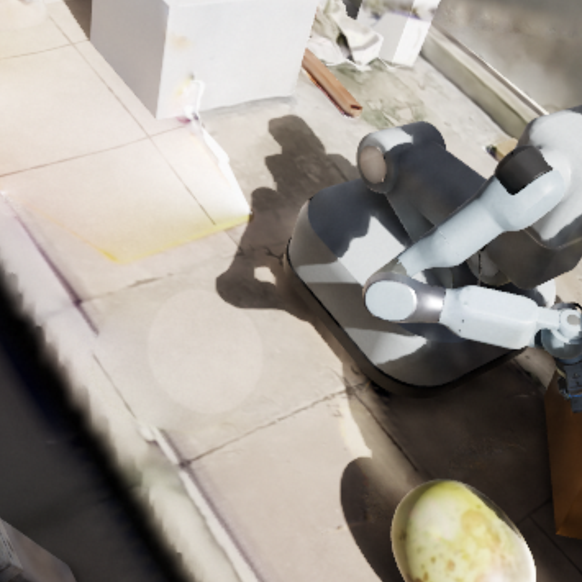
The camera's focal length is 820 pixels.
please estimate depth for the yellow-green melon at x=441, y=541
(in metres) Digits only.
1.54
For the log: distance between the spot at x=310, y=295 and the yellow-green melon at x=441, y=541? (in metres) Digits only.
0.77
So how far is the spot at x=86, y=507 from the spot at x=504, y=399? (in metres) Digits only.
1.08
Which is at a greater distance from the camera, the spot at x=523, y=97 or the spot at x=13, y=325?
spot at x=523, y=97
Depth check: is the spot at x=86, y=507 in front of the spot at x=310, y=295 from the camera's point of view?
Yes
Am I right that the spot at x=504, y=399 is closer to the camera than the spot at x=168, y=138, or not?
Yes
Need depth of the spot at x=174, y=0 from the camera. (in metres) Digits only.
2.28
